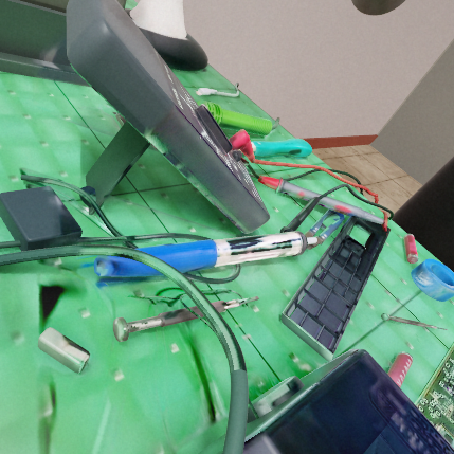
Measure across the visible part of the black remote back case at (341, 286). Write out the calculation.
Real size ≈ 4.6 cm
Edge pixels: (310, 272), (360, 295)
Apparent size = √((360 − 310)² + (295 − 272)²) = 55 px
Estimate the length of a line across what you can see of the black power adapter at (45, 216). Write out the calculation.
Real size ≈ 4.0 cm
Edge pixels: (4, 222), (70, 214)
Apparent size = √((70 − 4)² + (222 − 214)²) = 66 px
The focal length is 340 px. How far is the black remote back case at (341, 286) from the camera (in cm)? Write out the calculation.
Depth = focal length × real size ÷ apparent size = 340 × 4.6 ÷ 55 = 28.4 cm
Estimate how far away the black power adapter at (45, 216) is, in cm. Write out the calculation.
Depth = focal length × real size ÷ apparent size = 340 × 4.0 ÷ 66 = 20.6 cm
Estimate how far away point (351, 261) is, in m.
0.315
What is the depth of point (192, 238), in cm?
26.4
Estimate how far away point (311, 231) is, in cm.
32.1
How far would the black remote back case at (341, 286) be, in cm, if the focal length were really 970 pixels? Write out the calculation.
Depth = focal length × real size ÷ apparent size = 970 × 4.6 ÷ 55 = 81.1 cm
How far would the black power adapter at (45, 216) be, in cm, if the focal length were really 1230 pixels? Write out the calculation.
Depth = focal length × real size ÷ apparent size = 1230 × 4.0 ÷ 66 = 74.5 cm
